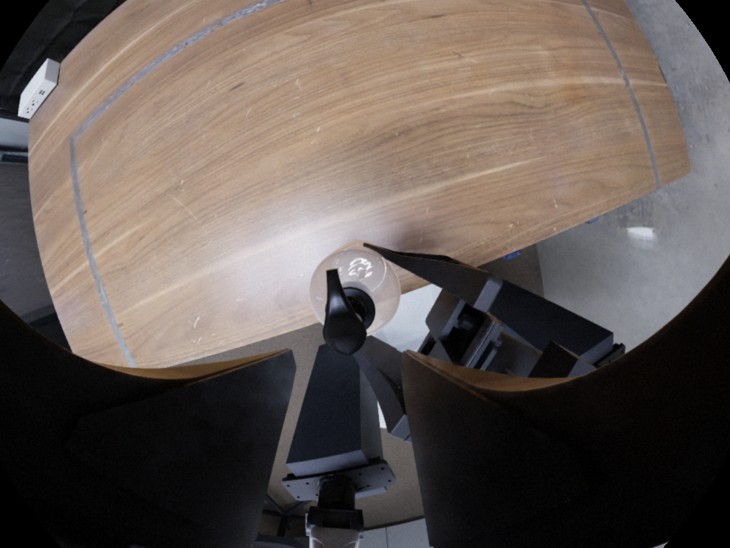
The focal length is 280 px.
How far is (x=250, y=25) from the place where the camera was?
268mm

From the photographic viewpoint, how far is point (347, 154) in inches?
12.33

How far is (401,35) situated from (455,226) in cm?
27.1

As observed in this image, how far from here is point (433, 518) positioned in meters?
0.052

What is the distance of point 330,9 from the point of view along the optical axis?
0.880 feet

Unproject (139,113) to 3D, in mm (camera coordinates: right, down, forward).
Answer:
(-344, -242, 285)

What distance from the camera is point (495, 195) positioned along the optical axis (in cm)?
32.6

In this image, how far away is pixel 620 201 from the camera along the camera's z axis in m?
0.329

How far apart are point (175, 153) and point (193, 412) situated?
398 millimetres

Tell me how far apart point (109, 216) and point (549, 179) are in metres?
0.666

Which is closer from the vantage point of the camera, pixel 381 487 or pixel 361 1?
pixel 361 1

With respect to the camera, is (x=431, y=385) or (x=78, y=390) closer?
(x=78, y=390)

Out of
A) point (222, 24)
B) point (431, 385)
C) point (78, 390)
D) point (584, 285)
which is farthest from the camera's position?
point (584, 285)

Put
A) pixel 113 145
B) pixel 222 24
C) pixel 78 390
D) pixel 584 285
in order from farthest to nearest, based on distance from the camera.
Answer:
pixel 584 285 → pixel 113 145 → pixel 222 24 → pixel 78 390

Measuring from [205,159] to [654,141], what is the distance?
2.613 ft

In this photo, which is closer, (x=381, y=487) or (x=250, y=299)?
(x=250, y=299)

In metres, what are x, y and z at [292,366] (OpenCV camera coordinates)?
(-0.028, 0.036, 0.103)

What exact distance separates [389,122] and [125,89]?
1.438 feet

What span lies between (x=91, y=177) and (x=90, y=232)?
0.095m

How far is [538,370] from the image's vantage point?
0.120 meters

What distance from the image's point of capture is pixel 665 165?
314 mm

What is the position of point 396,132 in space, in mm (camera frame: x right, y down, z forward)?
(37, -170, 309)

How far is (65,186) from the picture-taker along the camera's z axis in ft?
0.972
